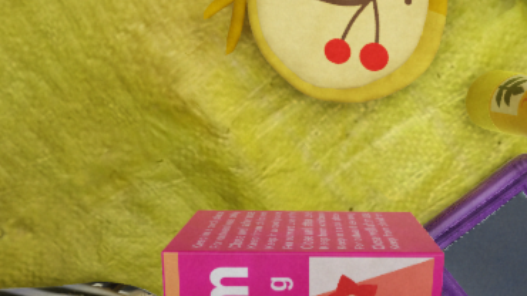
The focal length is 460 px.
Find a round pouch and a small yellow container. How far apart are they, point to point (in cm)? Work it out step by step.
Round pouch: at (349, 33), depth: about 21.6 cm
Small yellow container: at (494, 90), depth: about 21.0 cm
Gap across the image: about 7.2 cm
Depth gap = 21.6 - 21.0 = 0.6 cm
Total distance = sqrt(gap across the image^2 + depth gap^2) = sqrt(7.2^2 + 0.6^2) = 7.2 cm
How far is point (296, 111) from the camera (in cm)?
24.0
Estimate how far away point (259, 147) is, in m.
0.236
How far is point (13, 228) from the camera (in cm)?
25.0
